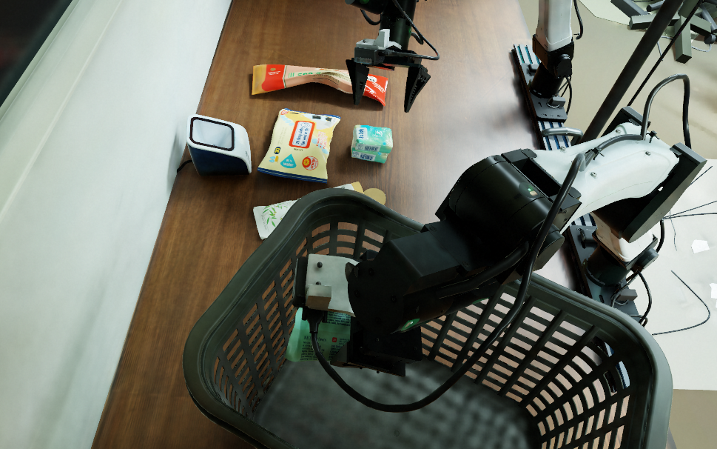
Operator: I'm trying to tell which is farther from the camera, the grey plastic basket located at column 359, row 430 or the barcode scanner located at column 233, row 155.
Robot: the barcode scanner
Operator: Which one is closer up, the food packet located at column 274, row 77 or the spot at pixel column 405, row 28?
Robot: the spot at pixel column 405, row 28
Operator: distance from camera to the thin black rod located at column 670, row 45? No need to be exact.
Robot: 80 centimeters
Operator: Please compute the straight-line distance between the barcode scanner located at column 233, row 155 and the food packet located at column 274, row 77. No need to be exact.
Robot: 28 centimeters
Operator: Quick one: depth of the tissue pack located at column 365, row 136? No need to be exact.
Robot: 102 centimeters
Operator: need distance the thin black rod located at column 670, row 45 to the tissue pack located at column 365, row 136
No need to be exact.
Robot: 52 centimeters
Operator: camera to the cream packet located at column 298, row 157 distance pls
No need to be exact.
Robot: 99 centimeters
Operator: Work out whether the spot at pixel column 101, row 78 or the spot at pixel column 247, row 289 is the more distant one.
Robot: the spot at pixel column 101, row 78
